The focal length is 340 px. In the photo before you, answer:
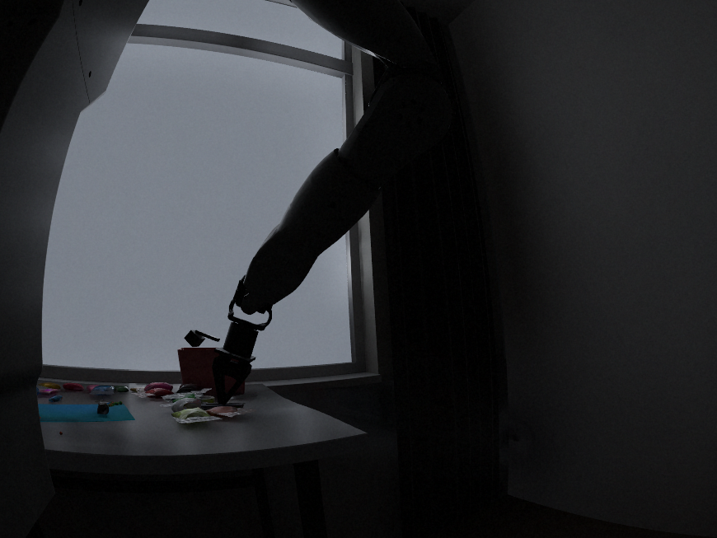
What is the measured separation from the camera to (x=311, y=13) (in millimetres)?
374

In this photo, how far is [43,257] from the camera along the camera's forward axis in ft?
0.735

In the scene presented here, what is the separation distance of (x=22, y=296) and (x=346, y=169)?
407 mm

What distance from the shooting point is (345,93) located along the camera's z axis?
1490mm

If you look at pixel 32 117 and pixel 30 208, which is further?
pixel 30 208

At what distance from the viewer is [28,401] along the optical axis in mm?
184

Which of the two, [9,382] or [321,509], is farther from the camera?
[321,509]

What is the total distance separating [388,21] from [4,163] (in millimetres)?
426

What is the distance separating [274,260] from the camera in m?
0.544

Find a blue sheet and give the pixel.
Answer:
(77, 415)

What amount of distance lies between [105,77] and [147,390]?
0.647 m

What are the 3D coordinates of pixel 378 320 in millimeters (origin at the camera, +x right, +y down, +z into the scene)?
(71, 180, 1200)

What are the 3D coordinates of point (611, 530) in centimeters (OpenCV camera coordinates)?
(93.9, 100.5, 77.2)

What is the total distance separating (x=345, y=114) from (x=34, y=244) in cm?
140.1

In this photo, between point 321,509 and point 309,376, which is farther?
point 309,376

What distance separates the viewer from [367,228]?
1.274 meters

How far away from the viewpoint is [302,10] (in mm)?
381

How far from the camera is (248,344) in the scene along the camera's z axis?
1.985ft
